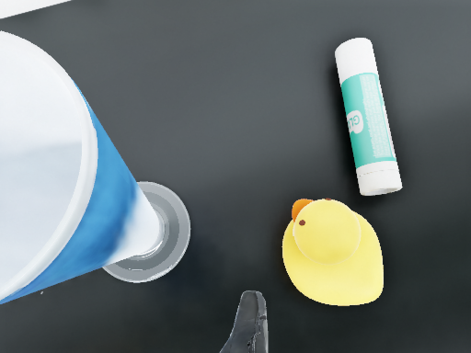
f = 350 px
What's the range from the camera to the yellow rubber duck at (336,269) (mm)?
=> 150 mm
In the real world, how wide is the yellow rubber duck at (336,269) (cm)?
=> 4.4 cm
